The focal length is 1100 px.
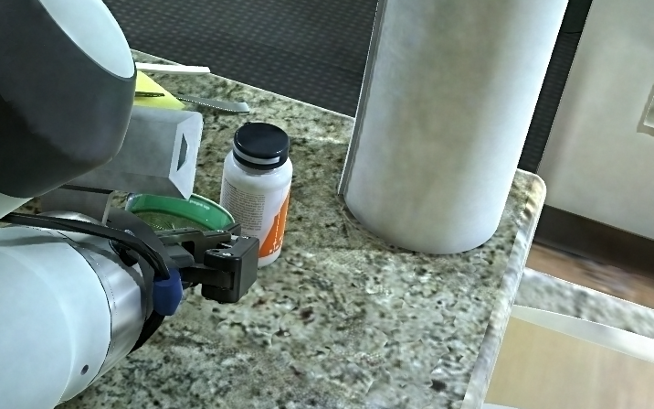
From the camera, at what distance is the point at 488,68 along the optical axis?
763 mm

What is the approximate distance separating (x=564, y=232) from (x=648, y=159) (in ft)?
0.88

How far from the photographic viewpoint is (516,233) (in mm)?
908

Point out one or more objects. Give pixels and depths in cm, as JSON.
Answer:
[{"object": "white paper towel roll", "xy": [463, 100], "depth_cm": 78.0}]

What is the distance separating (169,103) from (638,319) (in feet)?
1.54

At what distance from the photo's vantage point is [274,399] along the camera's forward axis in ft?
2.41

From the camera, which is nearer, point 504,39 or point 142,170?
point 142,170

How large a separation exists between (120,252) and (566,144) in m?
1.88

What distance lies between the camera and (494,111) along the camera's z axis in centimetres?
78.9

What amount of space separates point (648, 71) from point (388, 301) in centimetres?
149.5

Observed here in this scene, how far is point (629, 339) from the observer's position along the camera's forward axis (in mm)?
953

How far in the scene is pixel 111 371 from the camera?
2.407 ft

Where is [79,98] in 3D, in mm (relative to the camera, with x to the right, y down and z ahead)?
(-93, -40, 413)

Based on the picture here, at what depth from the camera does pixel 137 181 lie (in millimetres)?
544

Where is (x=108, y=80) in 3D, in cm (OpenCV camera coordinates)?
(-8.4, -4.8, 42.2)

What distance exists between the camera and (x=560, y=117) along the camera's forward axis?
7.482 feet

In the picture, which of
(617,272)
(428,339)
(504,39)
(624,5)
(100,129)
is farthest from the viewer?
(617,272)

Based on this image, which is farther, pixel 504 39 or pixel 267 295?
pixel 267 295
